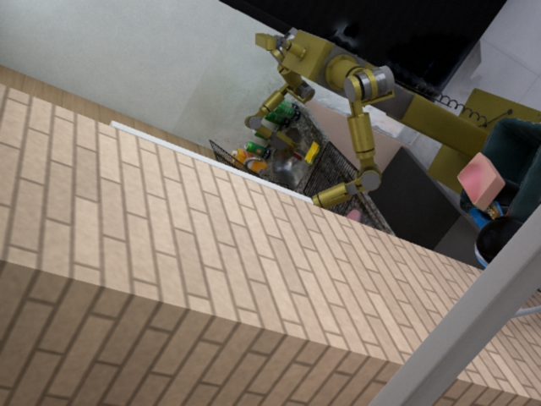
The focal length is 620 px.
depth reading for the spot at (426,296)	195 centimetres
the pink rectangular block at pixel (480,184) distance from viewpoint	248 centimetres
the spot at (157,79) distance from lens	331 centimetres
